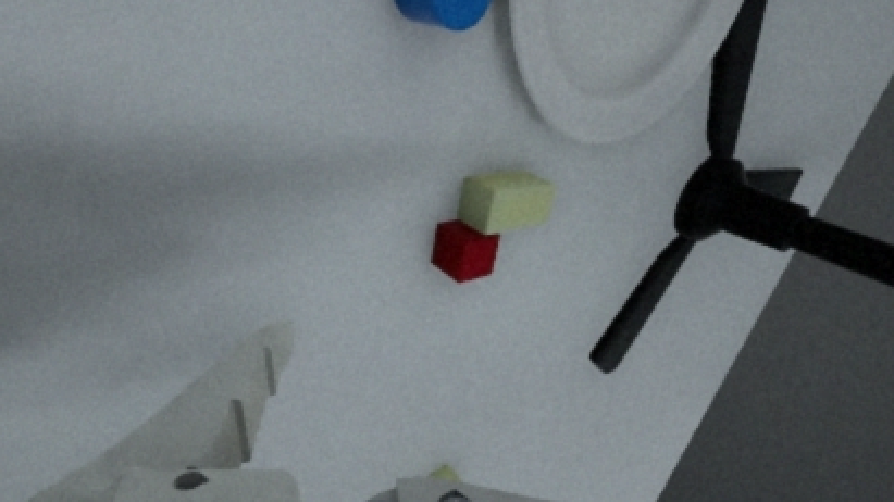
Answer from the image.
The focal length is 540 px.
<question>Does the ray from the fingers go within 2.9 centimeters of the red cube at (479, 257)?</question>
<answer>No</answer>
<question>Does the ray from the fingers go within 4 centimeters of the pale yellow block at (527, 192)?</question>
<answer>No</answer>
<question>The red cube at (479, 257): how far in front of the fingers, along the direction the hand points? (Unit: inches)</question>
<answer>3.3 inches from the fingertips.</answer>
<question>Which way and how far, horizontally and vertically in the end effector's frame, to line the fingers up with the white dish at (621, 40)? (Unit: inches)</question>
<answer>It's 4.7 inches to the right and 2.6 inches up in the gripper's frame.</answer>
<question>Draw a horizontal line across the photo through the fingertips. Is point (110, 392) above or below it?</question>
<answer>Point (110, 392) appears below the fingertips in the photo.</answer>
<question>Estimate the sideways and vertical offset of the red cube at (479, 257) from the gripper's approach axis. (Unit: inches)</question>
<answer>The alignment correction needed for the red cube at (479, 257) in the tool frame is 2.0 inches to the right and 0.7 inches down.</answer>
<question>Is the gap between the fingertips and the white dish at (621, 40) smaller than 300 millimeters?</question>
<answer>Yes</answer>
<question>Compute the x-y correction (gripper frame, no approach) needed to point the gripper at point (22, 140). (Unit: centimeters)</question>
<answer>In the gripper's frame, pointing the fingers straight at point (22, 140) calls for a shift of 8.2 centimeters to the left and 4.9 centimeters up.</answer>
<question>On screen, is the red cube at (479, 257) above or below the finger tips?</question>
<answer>In the image, the red cube at (479, 257) is above the finger tips.</answer>
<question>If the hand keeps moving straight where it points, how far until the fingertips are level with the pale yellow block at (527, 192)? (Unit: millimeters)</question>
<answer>About 94 millimeters.</answer>
